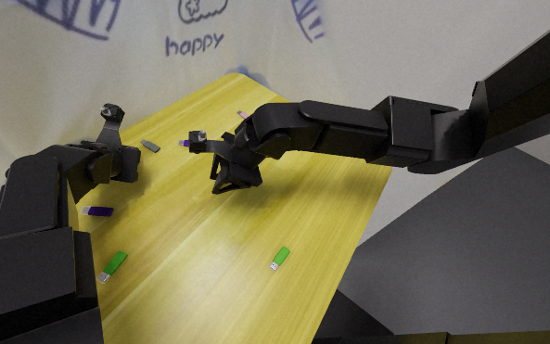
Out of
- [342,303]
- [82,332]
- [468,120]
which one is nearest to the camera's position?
[82,332]

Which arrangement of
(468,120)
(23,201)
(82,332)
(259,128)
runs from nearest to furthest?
(82,332) < (23,201) < (259,128) < (468,120)

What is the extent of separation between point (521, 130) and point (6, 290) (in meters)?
0.507

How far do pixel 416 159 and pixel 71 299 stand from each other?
0.473m

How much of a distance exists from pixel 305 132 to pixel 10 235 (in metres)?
0.347

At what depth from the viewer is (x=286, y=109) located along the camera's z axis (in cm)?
37.5

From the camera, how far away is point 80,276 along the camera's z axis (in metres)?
0.195

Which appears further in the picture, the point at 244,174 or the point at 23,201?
the point at 244,174

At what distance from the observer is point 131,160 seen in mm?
442

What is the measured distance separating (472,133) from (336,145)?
21.1cm

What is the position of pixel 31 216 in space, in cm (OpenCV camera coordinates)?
(-23.4, 4.3, 22.4)

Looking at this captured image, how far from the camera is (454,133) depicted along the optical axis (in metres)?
0.396

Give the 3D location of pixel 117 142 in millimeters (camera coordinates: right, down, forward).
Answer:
(-290, -55, 433)

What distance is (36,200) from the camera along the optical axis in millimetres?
241

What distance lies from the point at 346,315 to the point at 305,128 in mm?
825

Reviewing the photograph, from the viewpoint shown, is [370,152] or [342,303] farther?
[342,303]

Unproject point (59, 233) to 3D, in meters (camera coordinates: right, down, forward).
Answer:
(-0.198, 0.056, 0.214)

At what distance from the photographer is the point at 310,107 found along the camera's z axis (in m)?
0.373

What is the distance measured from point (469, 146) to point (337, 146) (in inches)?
8.17

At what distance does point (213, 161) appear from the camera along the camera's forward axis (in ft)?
1.468

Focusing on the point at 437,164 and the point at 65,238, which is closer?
the point at 65,238

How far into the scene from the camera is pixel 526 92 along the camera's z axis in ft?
0.790

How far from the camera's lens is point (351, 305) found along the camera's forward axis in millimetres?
902
